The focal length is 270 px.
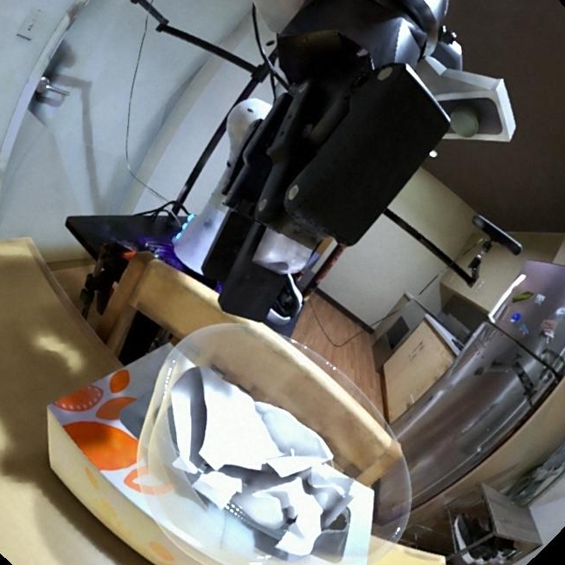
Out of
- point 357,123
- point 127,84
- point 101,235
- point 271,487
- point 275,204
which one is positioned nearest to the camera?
point 357,123

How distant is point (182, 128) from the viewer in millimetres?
1330

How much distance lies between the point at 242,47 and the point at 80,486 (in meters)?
1.861

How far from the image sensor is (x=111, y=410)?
126 mm

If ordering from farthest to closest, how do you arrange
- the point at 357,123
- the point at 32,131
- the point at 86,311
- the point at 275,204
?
1. the point at 32,131
2. the point at 86,311
3. the point at 275,204
4. the point at 357,123

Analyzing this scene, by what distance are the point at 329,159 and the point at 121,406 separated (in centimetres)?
16.9

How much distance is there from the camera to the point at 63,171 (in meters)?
0.947

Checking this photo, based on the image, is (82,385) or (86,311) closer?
(82,385)

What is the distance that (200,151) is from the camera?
64.62 inches

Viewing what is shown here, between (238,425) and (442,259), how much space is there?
0.892 meters

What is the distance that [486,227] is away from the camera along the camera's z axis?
1.955ft

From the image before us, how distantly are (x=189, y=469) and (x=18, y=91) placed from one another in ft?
3.920

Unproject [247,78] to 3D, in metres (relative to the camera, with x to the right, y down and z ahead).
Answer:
(-0.222, -1.359, 1.444)

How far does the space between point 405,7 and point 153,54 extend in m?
1.463

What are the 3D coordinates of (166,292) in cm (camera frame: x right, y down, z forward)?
(-15.5, 1.5, 34.3)

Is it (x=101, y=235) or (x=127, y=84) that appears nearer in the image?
(x=101, y=235)

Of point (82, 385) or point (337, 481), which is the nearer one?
point (337, 481)

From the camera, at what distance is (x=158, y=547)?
9.8 cm

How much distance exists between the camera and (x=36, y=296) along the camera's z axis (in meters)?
0.252

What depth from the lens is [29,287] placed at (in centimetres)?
25.1

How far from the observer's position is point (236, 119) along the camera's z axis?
1.427 feet

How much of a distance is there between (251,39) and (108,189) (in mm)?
1274

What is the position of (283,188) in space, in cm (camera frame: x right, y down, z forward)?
(0.1, -3.3, 9.2)
